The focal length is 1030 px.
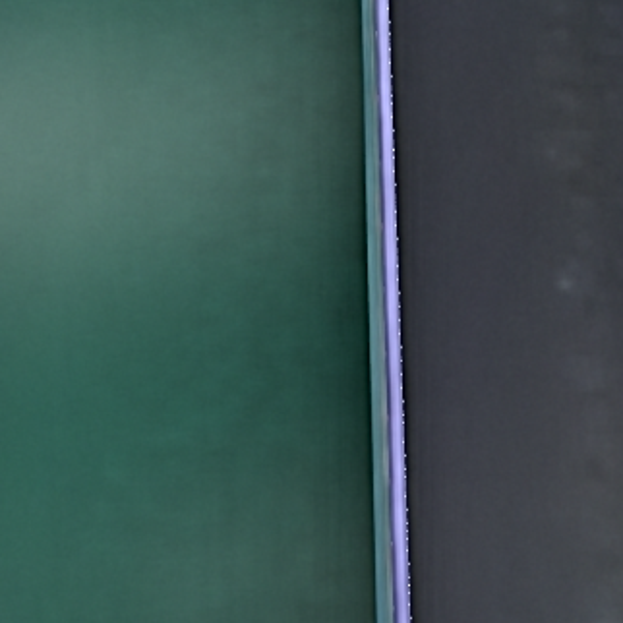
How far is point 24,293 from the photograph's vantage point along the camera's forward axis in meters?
0.173

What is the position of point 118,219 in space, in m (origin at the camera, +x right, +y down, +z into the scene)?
(-0.033, -0.016, 0.176)

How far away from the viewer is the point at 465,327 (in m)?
0.150

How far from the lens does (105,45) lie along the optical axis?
7.30 inches

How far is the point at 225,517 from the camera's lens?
0.533 feet

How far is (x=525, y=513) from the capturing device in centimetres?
14.2

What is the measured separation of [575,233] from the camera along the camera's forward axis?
0.503 feet

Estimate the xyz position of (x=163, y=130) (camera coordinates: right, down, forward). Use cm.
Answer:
(-2.6, -3.2, 18.1)

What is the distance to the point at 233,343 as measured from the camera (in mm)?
170

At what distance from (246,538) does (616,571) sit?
0.180 ft

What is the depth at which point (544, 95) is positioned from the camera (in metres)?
0.160

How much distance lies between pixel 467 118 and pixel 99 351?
7.0 centimetres

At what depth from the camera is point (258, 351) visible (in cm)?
16.9

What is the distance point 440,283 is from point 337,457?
3.3 centimetres

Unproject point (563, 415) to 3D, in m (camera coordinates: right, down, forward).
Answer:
(0.035, 0.014, 0.146)
